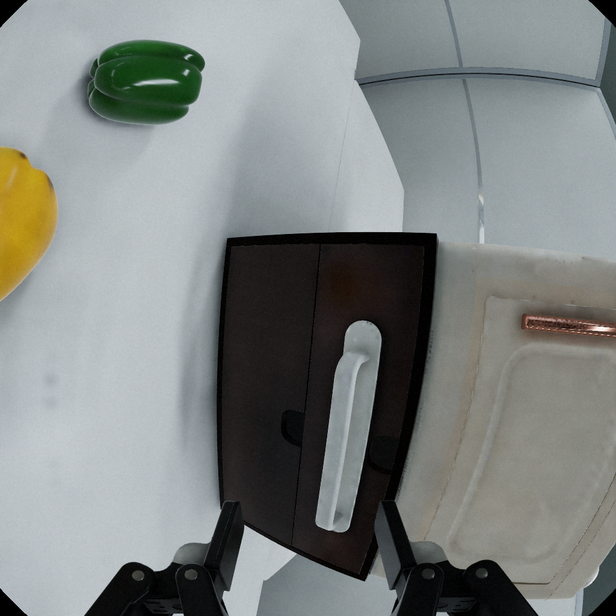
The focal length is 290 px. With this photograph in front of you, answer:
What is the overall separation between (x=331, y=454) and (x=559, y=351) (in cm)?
18.3

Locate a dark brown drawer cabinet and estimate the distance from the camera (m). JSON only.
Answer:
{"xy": [298, 477], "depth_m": 0.245}

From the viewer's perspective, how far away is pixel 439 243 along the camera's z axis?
19.6cm

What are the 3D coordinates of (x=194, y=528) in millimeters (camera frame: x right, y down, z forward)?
(-143, 277, 266)

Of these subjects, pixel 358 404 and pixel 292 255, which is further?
pixel 292 255

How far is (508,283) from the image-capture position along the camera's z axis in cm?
16.7

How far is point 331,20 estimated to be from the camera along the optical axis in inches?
16.36

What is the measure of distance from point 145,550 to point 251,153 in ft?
1.571

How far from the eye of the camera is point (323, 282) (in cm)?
23.3

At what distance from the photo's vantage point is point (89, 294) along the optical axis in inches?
6.79

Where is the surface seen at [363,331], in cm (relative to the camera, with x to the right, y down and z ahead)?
(4.1, 1.8, 21.1)

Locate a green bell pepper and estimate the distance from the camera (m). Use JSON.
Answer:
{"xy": [158, 69], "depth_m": 0.123}

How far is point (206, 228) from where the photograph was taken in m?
0.267

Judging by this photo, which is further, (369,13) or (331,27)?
(369,13)

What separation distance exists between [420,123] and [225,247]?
46.60 inches

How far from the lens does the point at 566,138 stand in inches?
26.73

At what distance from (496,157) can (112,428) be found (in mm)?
1314

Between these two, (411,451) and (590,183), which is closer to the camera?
(411,451)

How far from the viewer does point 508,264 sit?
0.549ft
